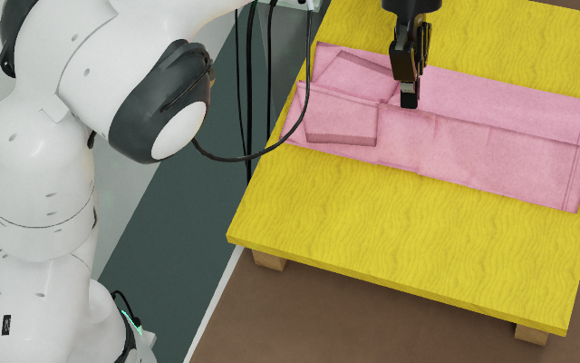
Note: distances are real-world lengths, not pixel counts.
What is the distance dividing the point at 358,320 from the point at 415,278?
0.129 meters

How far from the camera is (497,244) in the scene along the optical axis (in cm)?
129.0

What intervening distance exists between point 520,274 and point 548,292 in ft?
0.131

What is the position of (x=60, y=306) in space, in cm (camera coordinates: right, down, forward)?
(-24.8, 13.5, 111.9)

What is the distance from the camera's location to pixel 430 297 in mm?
1275

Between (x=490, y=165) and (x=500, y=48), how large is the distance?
0.722ft

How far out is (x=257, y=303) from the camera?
54.91 inches

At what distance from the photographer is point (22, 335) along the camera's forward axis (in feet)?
3.583

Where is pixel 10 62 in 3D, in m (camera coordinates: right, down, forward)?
(-0.258, -0.110, 0.957)

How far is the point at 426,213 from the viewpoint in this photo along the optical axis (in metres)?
1.324

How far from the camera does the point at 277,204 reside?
1.353m

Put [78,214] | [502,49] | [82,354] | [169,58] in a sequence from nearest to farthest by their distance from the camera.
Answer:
[169,58] → [78,214] → [82,354] → [502,49]

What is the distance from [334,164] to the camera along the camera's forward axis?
4.522 ft

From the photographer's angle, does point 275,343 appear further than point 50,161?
Yes

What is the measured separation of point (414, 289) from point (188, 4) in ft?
1.709

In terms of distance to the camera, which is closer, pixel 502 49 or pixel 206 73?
pixel 206 73

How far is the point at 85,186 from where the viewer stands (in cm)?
99.4
